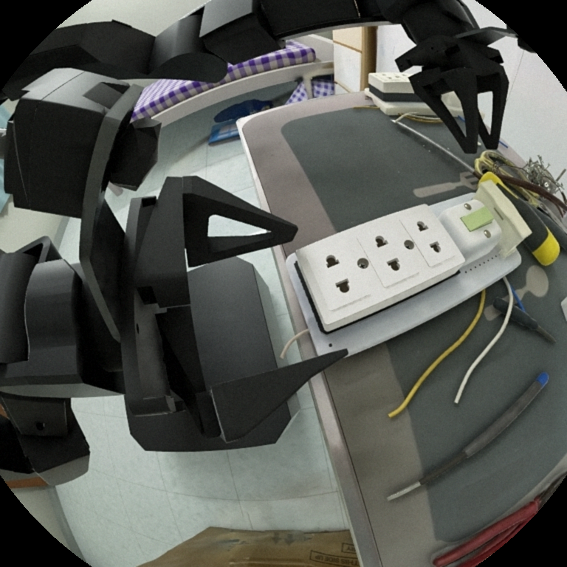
how far away is the brown framed eyeglasses at x=506, y=173 from the camera in this shot
I need it in inches. Number only.
7
Compute the depth of the white power strip at x=483, y=251 in camera coordinates. I need it in inches. Number only.
6
Please report the distance between the lens and the dark grey screwdriver at x=517, y=311. I need it in inches. Number only.
5
From the camera's point of view, which is nearer: the yellow grey handled screwdriver at x=547, y=244 or the slim blue tipped screwdriver at x=503, y=422?
slim blue tipped screwdriver
From this vantage point, how far off is the point at x=182, y=419? I need it in inches. Number only.
24
What's the distance to the point at x=314, y=126 from the camera position? I need it in inches. Number only.
12
How far does the camera sit from the point at x=452, y=451? I need it in inches. Number only.
5
